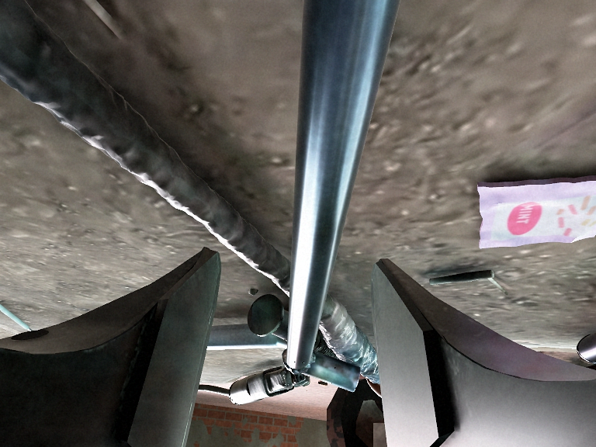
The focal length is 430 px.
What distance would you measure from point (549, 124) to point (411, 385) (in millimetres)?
92

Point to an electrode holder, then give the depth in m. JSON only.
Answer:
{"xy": [276, 377], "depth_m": 0.499}

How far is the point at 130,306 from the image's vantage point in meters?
0.092

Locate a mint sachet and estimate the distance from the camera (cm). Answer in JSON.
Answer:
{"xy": [529, 202], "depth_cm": 15.9}

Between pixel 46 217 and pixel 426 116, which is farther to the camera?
pixel 46 217

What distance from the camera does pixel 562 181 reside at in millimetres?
147

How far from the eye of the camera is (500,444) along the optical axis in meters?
0.060

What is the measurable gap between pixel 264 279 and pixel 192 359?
17.4 cm

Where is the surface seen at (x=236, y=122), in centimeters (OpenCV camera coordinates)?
(-2.1, -3.5, 14.8)

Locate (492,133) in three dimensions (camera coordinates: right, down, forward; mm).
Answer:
(62, -29, 137)

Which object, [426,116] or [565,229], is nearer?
[426,116]

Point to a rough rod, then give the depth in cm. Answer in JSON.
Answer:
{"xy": [37, 58], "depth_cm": 11.3}

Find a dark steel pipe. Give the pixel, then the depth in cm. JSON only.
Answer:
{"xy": [331, 128], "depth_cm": 10.2}

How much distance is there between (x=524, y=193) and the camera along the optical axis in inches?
6.10

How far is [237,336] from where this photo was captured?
1.208ft

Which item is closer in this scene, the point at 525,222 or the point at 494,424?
the point at 494,424

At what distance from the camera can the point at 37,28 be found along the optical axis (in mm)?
112

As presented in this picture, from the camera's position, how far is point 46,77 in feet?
0.380

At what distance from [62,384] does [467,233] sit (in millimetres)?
173

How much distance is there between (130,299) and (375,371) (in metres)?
0.309

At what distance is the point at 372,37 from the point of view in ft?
0.268
